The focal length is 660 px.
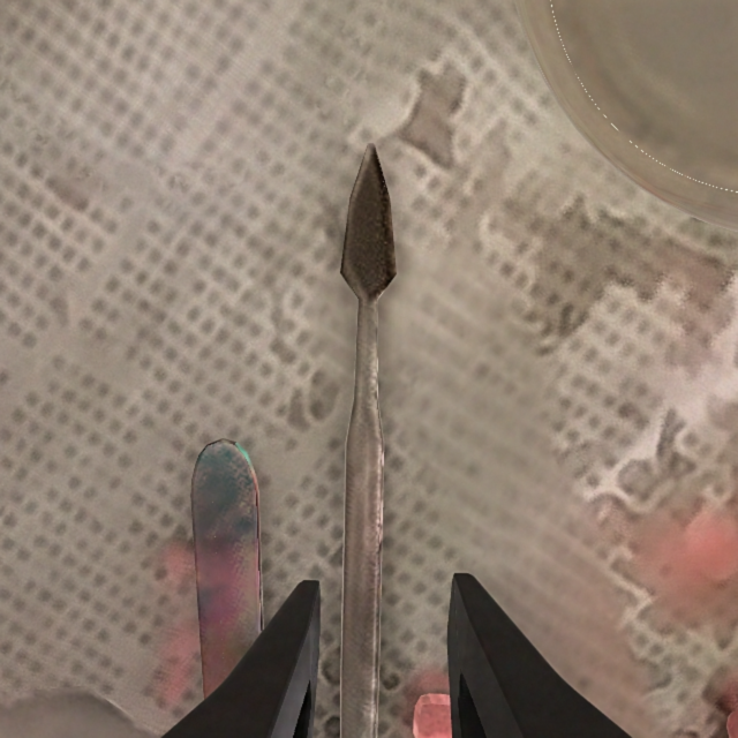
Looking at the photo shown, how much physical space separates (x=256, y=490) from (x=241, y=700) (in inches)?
1.90

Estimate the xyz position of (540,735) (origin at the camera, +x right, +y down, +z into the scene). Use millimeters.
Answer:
(16, 34, 62)

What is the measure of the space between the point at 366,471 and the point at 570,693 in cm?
5.2

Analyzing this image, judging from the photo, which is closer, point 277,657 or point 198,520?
point 277,657

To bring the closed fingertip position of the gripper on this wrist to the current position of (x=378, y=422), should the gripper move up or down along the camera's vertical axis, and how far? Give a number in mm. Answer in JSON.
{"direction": "up", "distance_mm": 30}

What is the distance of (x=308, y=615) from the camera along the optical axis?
92 millimetres

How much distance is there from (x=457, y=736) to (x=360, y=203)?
0.274 ft

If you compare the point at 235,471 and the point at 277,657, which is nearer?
the point at 277,657

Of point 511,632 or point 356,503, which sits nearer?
point 511,632

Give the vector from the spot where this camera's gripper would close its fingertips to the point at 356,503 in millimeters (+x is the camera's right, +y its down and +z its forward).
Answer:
(-5, -16, 5)

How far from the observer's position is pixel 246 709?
0.07 meters

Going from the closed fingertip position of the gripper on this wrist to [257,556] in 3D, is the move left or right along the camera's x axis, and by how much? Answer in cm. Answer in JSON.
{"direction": "left", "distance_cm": 2.2}

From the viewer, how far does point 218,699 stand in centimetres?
7.0

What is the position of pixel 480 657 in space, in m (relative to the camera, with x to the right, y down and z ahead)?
(0.014, 0.035, 0.080)

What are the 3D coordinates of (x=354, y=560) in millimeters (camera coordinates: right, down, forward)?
(-2, 33, 115)

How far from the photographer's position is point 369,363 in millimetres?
113

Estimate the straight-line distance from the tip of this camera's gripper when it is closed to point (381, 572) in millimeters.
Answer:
9

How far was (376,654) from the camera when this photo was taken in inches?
4.61

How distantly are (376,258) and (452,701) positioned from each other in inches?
2.80

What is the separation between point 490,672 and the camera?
2.95 inches

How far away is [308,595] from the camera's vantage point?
9.9 centimetres

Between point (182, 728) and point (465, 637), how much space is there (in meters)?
0.04

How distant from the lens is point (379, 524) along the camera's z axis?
4.53 inches

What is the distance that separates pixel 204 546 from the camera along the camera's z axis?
11.6 cm

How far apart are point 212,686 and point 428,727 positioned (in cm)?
3.9
